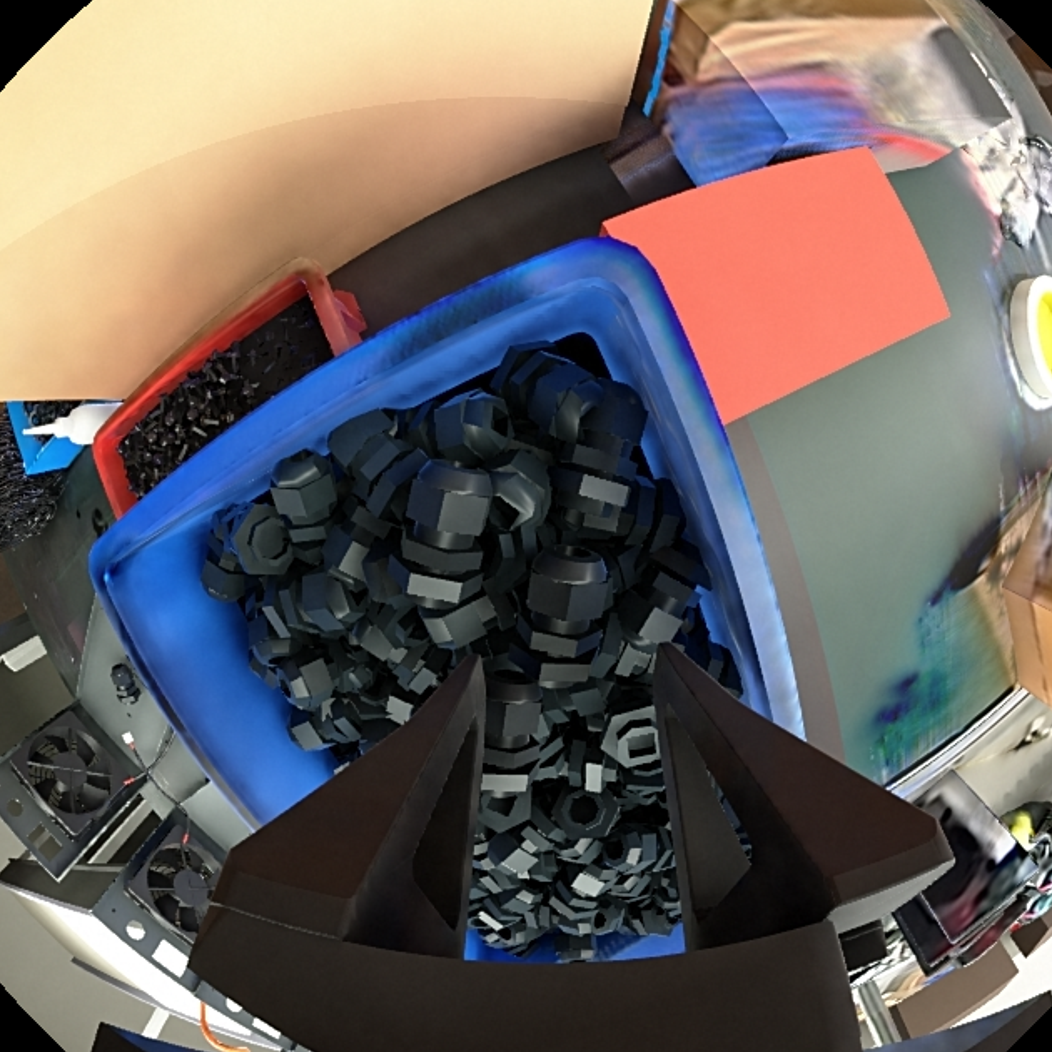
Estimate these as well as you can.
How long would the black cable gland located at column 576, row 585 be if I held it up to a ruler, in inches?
1.4in

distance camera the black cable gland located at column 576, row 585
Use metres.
0.107m

